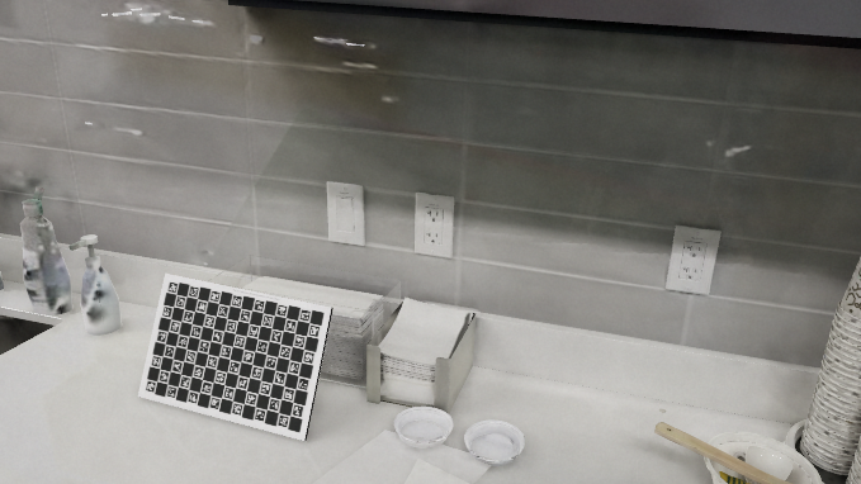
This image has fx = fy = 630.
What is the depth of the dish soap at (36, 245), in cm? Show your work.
Physical size: about 23.1 cm
Edges: (23, 201), (57, 313)
Size in pixels = sqrt((57 - 23)^2 + (313 - 201)^2) = 117 px
Depth = focal length * physical size / size in pixels = 630 * 23.1 / 117 = 124.4 cm
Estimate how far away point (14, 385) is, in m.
1.045
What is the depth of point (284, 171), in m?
1.165
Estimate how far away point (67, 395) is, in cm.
102.8
